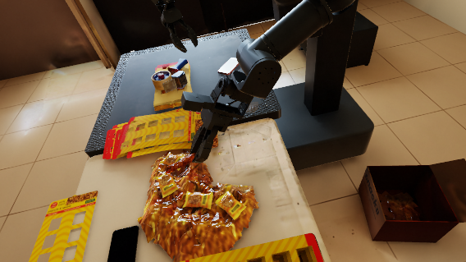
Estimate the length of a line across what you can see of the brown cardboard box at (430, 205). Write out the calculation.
True size ≈ 38.6 cm
Opposite edges: (427, 165), (433, 243)
Size in the image = √((433 - 427)² + (243 - 165)²) = 78 px
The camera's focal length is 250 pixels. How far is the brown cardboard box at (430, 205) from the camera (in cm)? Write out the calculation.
Distance from the camera = focal length · true size / size in the image = 250 · 38.6 / 78 = 123.7 cm
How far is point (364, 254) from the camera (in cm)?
128.0
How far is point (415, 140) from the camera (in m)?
1.72
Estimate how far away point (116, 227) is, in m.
0.76
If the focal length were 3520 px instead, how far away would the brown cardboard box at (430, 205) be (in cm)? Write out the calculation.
Distance from the camera = focal length · true size / size in the image = 3520 · 38.6 / 78 = 1741.9 cm
